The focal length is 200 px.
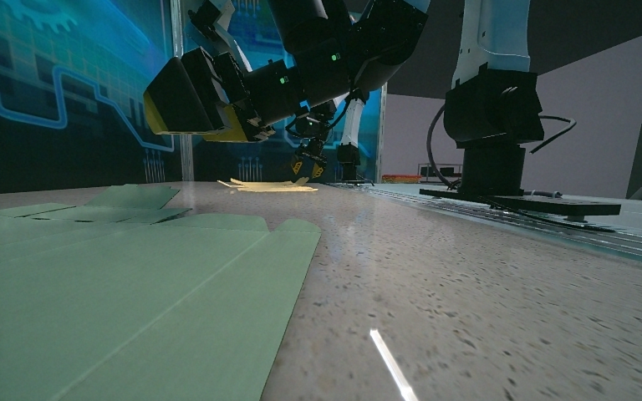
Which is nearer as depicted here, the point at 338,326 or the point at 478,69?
the point at 338,326

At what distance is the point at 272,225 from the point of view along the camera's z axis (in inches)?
7.12

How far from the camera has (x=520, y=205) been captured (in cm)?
20.5

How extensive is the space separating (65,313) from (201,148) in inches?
45.73

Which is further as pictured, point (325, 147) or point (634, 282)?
point (325, 147)

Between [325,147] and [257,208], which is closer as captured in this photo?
[257,208]

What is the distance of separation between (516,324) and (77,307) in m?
0.140

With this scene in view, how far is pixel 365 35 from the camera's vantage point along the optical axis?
0.637ft

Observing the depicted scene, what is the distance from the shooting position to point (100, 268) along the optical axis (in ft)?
0.291

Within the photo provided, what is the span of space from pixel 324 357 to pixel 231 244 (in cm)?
9.3

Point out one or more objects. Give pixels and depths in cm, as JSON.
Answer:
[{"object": "yellow cardboard box", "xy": [258, 184], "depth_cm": 75.9}]

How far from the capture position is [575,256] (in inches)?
4.79

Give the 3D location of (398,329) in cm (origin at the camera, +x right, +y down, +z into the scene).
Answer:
(2.3, 3.9, 6.0)

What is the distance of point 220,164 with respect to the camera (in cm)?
106.6

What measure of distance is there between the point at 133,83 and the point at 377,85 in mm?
890

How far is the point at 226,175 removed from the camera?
3.534ft

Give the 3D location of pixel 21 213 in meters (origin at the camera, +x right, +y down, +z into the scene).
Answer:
(-0.286, 0.012, 0.190)

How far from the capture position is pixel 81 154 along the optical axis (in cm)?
51.4
